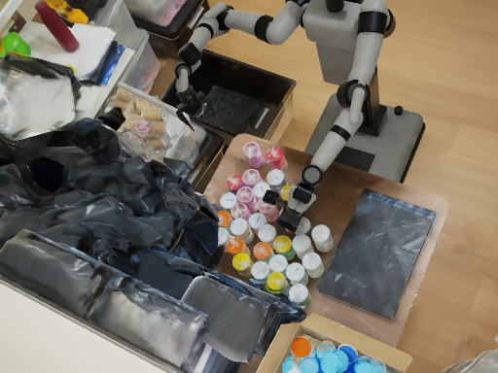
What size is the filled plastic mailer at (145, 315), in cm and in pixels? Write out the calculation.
Physical size ≈ 22.7 cm
Edge pixels: (108, 297), (192, 340)
Size in the image = √((192 - 108)² + (340 - 297)²) = 94 px
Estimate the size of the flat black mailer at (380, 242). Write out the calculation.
Physical size ≈ 39.7 cm
Edge pixels: (355, 305), (398, 199)
Size in the image = √((398 - 355)² + (305 - 199)²) = 114 px
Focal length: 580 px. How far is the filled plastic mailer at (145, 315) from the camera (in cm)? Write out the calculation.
Depth = focal length × physical size / size in the image = 580 × 22.7 / 94 = 140.1 cm
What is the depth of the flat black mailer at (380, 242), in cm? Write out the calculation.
Depth = focal length × physical size / size in the image = 580 × 39.7 / 114 = 202.0 cm
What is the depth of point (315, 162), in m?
1.768
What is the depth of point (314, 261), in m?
1.885
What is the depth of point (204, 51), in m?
3.098
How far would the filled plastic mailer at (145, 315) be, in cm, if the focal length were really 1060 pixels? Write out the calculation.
Depth = focal length × physical size / size in the image = 1060 × 22.7 / 94 = 256.0 cm
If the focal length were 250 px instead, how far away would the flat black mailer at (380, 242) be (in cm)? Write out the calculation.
Depth = focal length × physical size / size in the image = 250 × 39.7 / 114 = 87.1 cm
